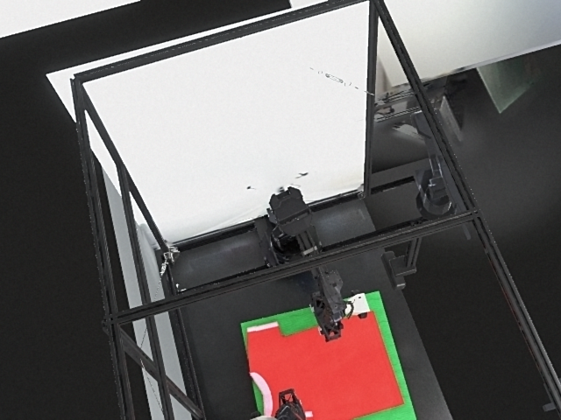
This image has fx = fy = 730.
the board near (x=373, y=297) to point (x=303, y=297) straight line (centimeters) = 24
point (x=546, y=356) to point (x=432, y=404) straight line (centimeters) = 105
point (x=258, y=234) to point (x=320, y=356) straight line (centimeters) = 51
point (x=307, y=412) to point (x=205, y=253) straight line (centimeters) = 68
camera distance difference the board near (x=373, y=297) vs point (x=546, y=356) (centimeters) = 108
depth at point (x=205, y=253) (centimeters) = 256
